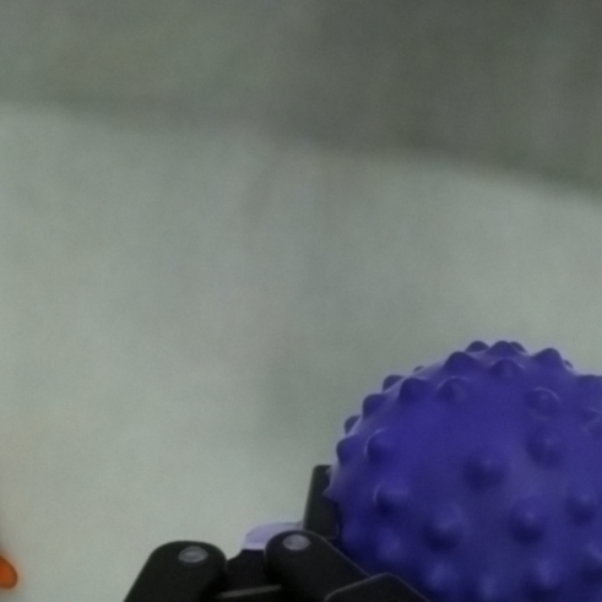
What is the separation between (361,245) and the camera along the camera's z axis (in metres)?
0.213

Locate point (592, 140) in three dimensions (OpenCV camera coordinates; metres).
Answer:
(0.098, -0.056, 0.202)

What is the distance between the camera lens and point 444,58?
20.1cm

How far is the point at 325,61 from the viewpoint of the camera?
204mm

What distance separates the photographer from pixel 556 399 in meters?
0.118

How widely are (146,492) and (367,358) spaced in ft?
0.318

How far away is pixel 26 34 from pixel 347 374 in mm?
168

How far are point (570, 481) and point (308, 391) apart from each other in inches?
4.84

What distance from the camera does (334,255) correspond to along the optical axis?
21.4 cm

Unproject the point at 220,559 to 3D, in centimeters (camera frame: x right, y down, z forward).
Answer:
(-1.4, 4.5, 10.6)

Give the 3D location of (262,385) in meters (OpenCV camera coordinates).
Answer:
(-0.013, 0.029, 0.222)

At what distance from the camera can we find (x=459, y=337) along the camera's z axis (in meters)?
0.215

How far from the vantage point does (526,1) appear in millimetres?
196

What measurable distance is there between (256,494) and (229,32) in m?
0.162

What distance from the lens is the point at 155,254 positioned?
0.217 m

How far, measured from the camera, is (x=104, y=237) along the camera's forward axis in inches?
8.56
